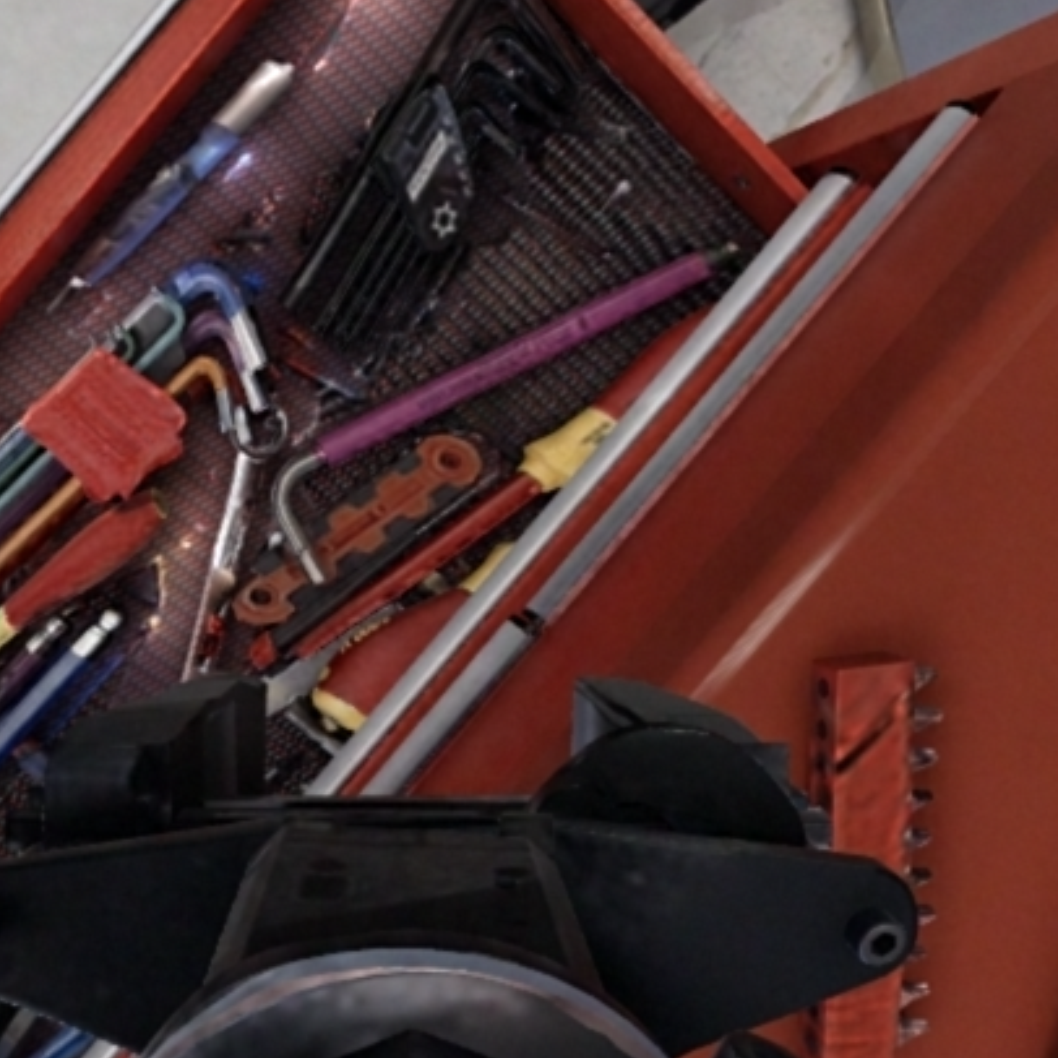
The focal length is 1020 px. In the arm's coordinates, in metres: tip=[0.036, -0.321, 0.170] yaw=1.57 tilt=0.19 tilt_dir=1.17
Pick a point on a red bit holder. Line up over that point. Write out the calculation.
Red bit holder: pixel (850, 686)
Going straight down, the gripper lands at: (312, 546)
Gap right in the picture ≈ 0.083 m
Gap up in the picture ≈ 0.004 m
Picture right, in the arm's axes = (cos(yaw), sin(yaw)) = (cos(1.57), sin(1.57)) = (0.001, 1.000)
Picture up, in the arm's axes = (-sin(yaw), cos(yaw)) = (-1.000, 0.001)
Move = gap right × picture right + gap up × picture up = 0.083 × (0.001, 1.000) + 0.004 × (-1.000, 0.001) = (-0.004, 0.083) m
Goal = tip + move = (0.036, -0.321) + (-0.004, 0.083) = (0.032, -0.238) m
Length of the move = √((-0.004)² + 0.083²) = 0.083 m
Lined up before the move (within 0.02 m)? 0.083 ≥ 0.02, so no
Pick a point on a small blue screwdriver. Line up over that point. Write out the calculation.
Small blue screwdriver: pixel (259, 87)
Going straight down, the gripper lands at: (312, 546)
Gap right in the picture ≈ -0.016 m
Gap up in the picture ≈ 0.158 m
Picture right, in the arm's axes = (cos(yaw), sin(yaw)) = (cos(1.57), sin(1.57)) = (0.001, 1.000)
Picture up, in the arm's axes = (-sin(yaw), cos(yaw)) = (-1.000, 0.001)
Move = gap right × picture right + gap up × picture up = -0.016 × (0.001, 1.000) + 0.158 × (-1.000, 0.001) = (-0.158, -0.016) m
Goal = tip + move = (0.036, -0.321) + (-0.158, -0.016) = (-0.122, -0.337) m
Length of the move = √((-0.158)² + (-0.016)²) = 0.159 m
Lined up before the move (within 0.02 m)? 0.159 ≥ 0.02, so no
